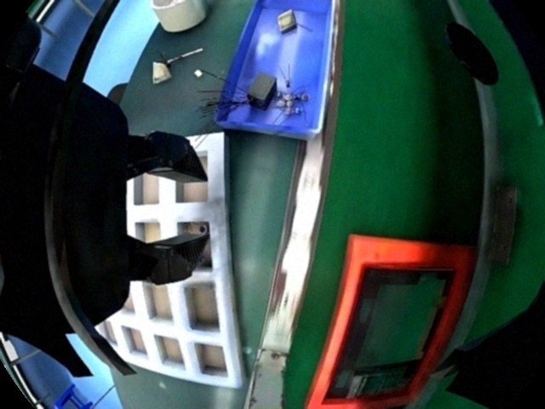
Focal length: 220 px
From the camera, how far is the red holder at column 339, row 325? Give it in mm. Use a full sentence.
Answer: The red holder at column 339, row 325 is at a depth of 228 millimetres.
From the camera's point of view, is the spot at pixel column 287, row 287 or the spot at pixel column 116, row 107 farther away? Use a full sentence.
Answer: Comparing the spot at pixel column 287, row 287 and the spot at pixel column 116, row 107, the more distant object is the spot at pixel column 287, row 287.
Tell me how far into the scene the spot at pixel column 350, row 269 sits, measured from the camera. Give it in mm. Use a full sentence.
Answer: The spot at pixel column 350, row 269 is at a depth of 228 millimetres.
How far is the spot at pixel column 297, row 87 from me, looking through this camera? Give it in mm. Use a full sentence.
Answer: Along the camera's viewing axis, the spot at pixel column 297, row 87 is 251 millimetres out.
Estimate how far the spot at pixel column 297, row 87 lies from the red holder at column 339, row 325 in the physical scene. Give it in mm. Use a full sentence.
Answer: The vector from the red holder at column 339, row 325 to the spot at pixel column 297, row 87 has a length of 306 millimetres.
